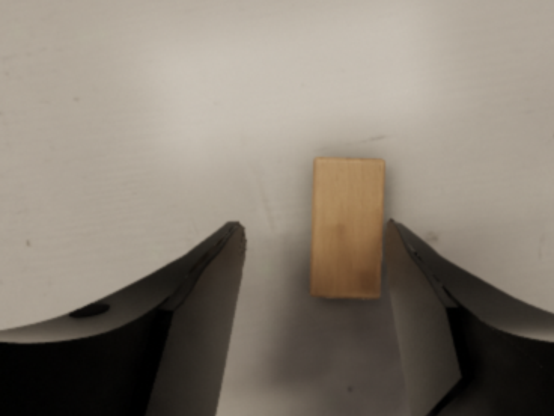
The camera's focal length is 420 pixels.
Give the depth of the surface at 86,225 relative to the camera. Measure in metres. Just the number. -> 0.21
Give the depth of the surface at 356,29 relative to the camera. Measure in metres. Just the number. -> 0.19
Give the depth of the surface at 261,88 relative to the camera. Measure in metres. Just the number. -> 0.19
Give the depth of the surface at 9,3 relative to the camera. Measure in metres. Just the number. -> 0.21
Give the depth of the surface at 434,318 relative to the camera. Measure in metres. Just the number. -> 0.09
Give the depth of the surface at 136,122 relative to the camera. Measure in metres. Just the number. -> 0.20
